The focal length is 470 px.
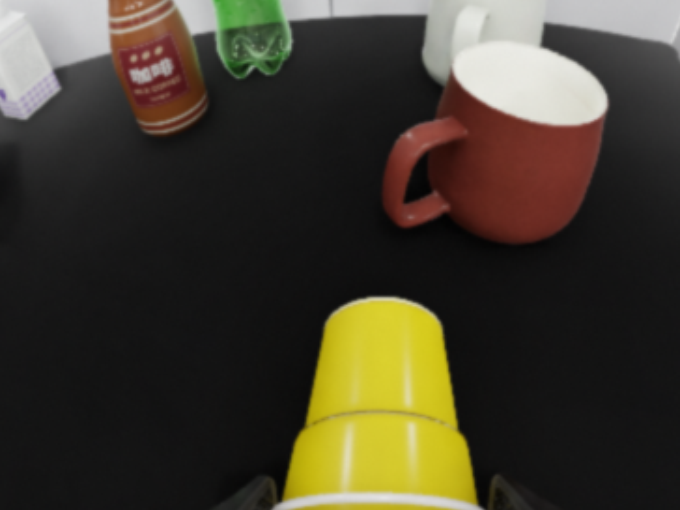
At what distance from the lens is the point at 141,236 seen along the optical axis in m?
0.28

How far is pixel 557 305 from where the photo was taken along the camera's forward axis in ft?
0.74

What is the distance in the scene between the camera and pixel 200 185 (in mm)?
298

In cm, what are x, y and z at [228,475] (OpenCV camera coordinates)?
(-5.1, 9.5, 18.5)

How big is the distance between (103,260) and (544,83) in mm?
283

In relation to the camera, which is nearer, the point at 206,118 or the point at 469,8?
the point at 469,8

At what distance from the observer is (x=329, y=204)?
0.28 metres

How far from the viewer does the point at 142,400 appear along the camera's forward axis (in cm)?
20.9

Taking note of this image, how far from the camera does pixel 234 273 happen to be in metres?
0.25

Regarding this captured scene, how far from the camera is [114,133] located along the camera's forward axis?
350 millimetres

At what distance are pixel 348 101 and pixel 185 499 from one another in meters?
0.29

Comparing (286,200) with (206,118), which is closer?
(286,200)

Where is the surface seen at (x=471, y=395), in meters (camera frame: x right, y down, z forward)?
(0.060, 0.064, 0.200)

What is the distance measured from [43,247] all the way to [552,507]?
1.068 ft

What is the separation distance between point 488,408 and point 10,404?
258 millimetres

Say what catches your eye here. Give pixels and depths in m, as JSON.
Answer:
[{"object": "white container", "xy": [17, 68], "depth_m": 0.361}, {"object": "yellow paper cup", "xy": [382, 359], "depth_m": 0.154}, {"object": "brown coffee bottle", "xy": [152, 81], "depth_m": 0.287}, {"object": "red mug", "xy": [525, 126], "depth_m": 0.184}, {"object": "green soda bottle", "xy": [243, 43], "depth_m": 0.343}]

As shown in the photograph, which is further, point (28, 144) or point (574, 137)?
point (28, 144)

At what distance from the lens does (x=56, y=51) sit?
1.462ft
